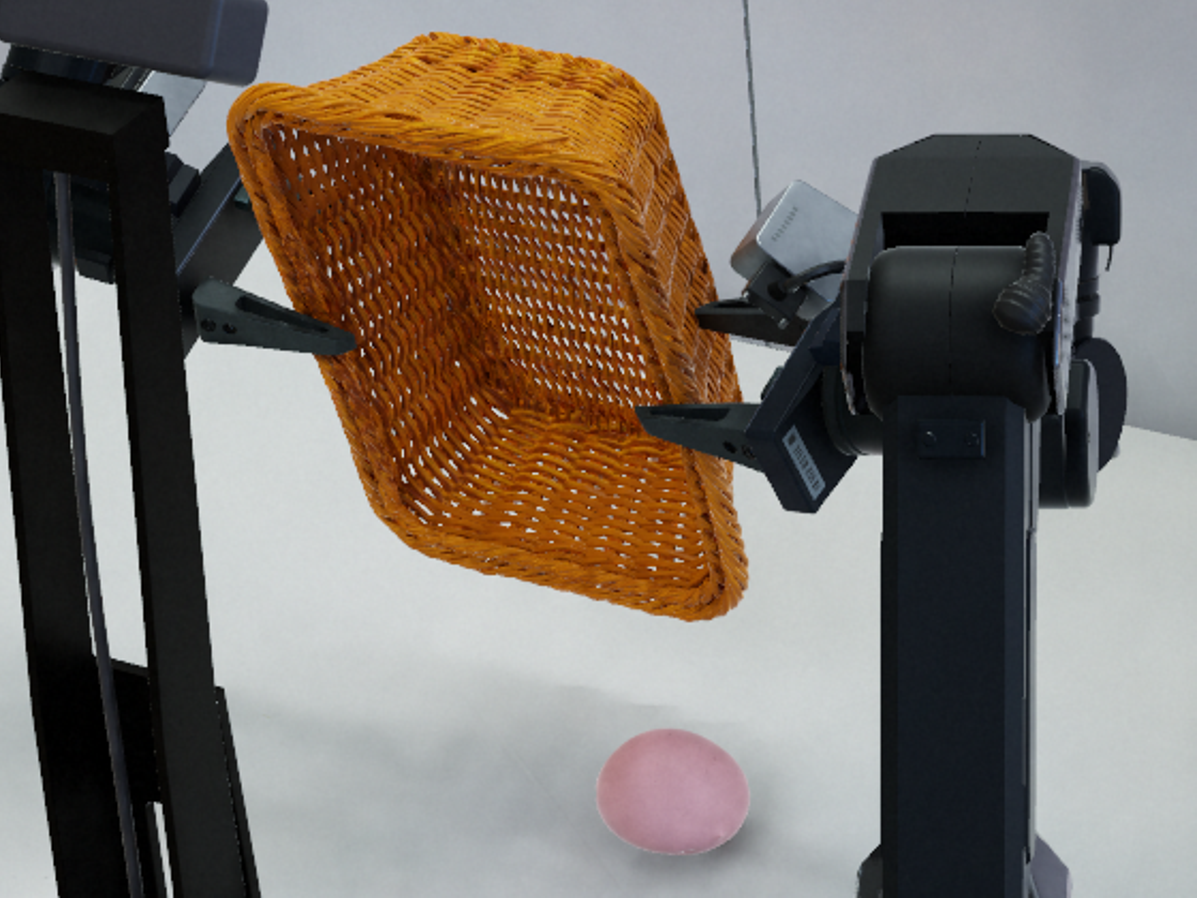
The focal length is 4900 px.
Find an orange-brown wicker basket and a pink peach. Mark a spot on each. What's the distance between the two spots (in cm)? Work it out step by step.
Orange-brown wicker basket: at (629, 163), depth ≈ 204.3 cm
Pink peach: at (646, 807), depth ≈ 216.4 cm
Difference in the image plane ≈ 27.8 cm
Depth difference = 216.4 - 204.3 = 12.1 cm
Distance = sqrt(difference in the image plane^2 + depth difference^2) = sqrt(27.8^2 + 12.1^2) = 30.3 cm
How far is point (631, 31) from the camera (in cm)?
256.2
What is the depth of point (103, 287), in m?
2.74
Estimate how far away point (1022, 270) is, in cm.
171.5
